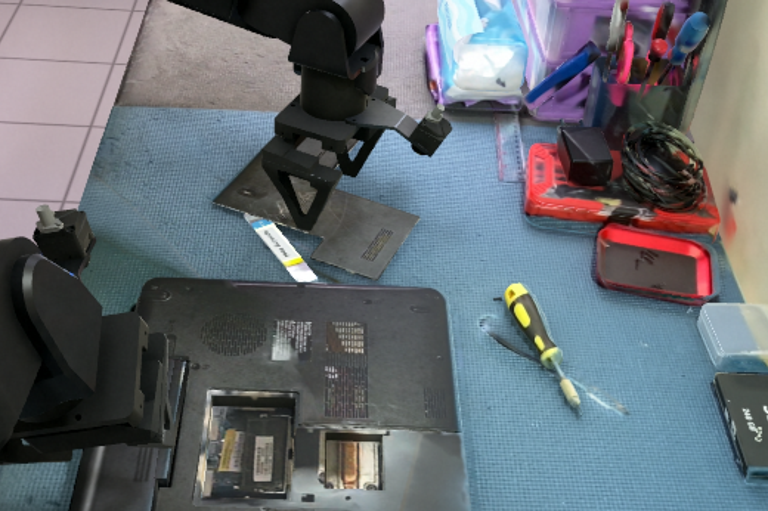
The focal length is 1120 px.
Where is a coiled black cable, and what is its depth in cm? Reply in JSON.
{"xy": [675, 176], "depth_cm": 101.3}
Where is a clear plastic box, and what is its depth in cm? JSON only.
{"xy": [762, 330], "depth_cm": 92.6}
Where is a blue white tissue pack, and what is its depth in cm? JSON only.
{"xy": [496, 50], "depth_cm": 116.3}
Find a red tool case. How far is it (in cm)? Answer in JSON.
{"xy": [597, 204], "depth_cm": 104.1}
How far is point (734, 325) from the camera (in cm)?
92.7
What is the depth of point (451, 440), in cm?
78.7
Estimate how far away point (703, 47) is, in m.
1.052
